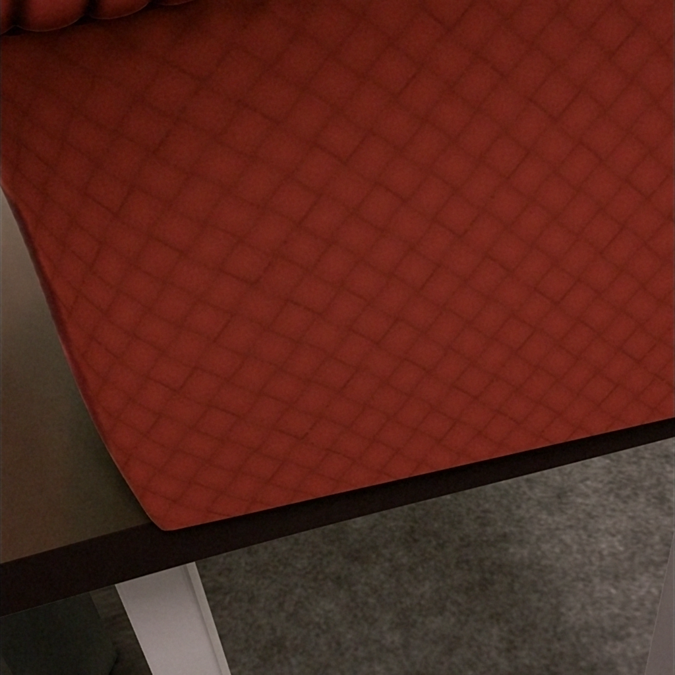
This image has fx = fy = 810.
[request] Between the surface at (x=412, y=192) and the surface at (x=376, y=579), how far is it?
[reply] 96.8 cm
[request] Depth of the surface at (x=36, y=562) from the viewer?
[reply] 26.7 cm
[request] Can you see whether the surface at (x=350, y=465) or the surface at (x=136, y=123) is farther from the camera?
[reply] the surface at (x=350, y=465)
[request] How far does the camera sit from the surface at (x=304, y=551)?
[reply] 116.5 cm
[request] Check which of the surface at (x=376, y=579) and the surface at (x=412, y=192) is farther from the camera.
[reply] the surface at (x=376, y=579)
